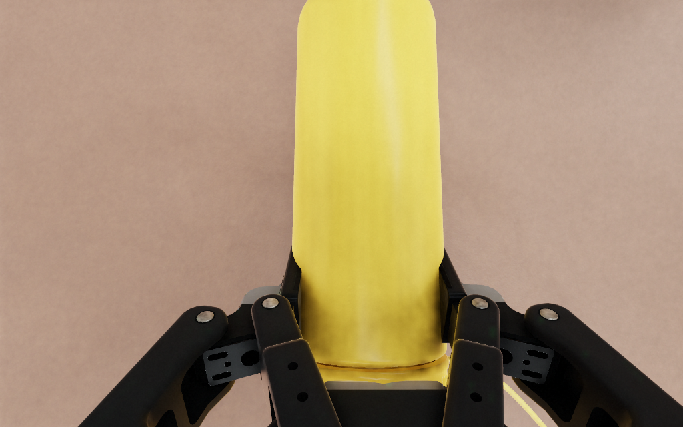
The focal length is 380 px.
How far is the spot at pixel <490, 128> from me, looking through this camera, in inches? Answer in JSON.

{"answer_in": 9.2}

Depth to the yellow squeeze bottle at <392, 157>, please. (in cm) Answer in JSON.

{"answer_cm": 13.3}

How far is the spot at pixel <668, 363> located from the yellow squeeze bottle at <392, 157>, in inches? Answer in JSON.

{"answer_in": 8.7}

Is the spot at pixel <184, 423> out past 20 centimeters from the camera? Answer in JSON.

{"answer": false}

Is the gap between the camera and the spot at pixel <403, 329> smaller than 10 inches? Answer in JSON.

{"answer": true}

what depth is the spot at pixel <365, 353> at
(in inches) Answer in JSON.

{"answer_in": 4.8}

